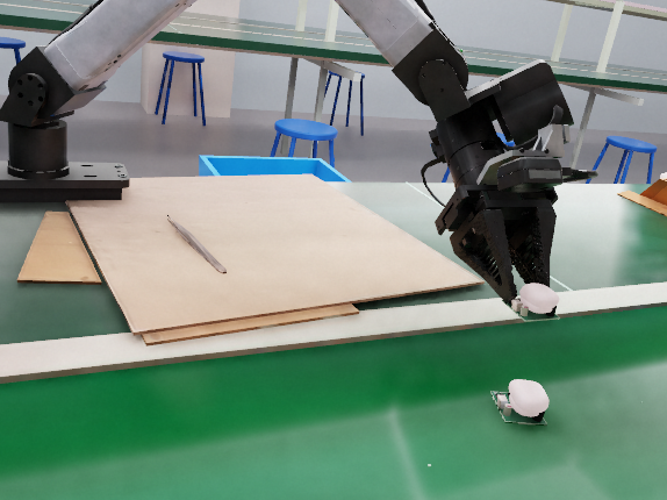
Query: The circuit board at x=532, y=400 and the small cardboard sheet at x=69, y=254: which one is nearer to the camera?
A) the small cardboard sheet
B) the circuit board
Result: B)
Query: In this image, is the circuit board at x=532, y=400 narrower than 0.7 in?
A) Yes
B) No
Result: B)
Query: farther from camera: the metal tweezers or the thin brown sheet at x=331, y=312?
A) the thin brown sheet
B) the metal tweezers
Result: B)
